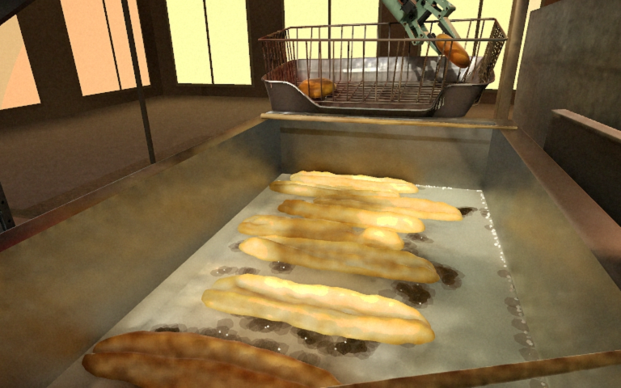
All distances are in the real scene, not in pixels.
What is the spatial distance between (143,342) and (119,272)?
3.46 inches

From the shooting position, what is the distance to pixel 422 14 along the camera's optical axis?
783 mm

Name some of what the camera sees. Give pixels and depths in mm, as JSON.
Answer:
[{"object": "dough strip", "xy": [284, 300], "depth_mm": 451}, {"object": "long wooden stick", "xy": [414, 123], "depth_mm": 711}, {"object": "brown wire basket", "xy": [487, 70], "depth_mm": 765}]

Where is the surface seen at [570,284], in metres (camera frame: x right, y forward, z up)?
(0.220, 0.319, -0.077)

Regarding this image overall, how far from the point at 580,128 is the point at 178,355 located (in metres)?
0.52

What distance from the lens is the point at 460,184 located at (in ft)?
2.61

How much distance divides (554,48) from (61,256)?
79.8 centimetres

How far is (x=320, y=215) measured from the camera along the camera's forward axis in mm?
672

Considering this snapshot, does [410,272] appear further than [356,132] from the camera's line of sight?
No

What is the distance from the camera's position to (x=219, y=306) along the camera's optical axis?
449mm

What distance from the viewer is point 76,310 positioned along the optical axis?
0.38 m

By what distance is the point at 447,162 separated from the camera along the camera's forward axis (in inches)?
30.99

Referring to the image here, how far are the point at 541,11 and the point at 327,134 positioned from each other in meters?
0.49

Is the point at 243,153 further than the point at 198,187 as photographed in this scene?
Yes

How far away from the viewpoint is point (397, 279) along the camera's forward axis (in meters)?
0.50

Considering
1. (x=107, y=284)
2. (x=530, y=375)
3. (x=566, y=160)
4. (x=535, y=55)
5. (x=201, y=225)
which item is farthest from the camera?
(x=535, y=55)

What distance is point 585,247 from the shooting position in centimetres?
29.8

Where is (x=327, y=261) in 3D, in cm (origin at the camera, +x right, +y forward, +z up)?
(2.3, 52.8, -9.4)
